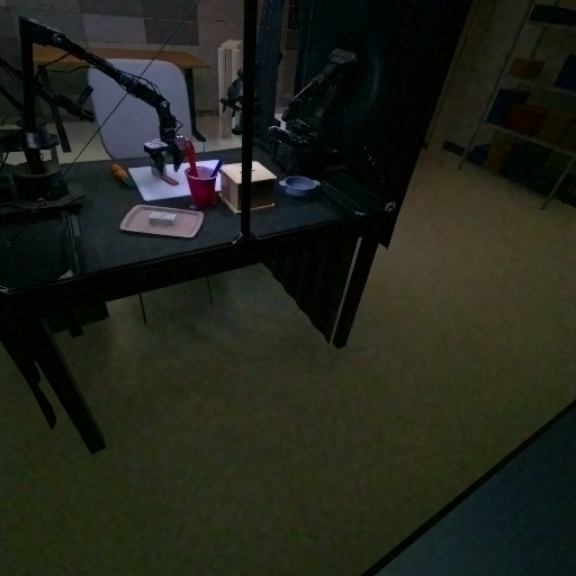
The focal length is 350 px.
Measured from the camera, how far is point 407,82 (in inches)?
43.03

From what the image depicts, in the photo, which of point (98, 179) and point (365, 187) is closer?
point (98, 179)

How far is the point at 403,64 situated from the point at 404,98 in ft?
0.313

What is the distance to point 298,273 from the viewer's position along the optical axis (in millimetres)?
1842

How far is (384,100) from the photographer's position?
1.190 m

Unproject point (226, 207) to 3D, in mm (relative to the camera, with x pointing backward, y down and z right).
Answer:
(-1181, -275, -209)

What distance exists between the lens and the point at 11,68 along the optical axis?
1212 mm

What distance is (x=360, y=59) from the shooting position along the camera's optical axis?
52.64 inches

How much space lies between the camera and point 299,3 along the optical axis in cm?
150.4

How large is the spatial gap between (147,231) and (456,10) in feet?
3.388

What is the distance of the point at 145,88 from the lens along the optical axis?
1.035 meters

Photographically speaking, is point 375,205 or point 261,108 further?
point 261,108

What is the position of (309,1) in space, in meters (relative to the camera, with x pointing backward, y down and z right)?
(-1.406, -1.164, 0.089)

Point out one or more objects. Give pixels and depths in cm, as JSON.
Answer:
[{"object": "red cup", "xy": [200, 192], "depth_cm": 111.0}, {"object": "grey blue pot", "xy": [299, 183], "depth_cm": 133.3}, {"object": "pinkish beige tray", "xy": [189, 217], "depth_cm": 109.9}]

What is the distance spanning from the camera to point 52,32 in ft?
2.720

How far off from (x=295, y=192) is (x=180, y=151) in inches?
15.95

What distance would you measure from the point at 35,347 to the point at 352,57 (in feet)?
4.585

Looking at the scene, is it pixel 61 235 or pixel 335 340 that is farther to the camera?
pixel 335 340
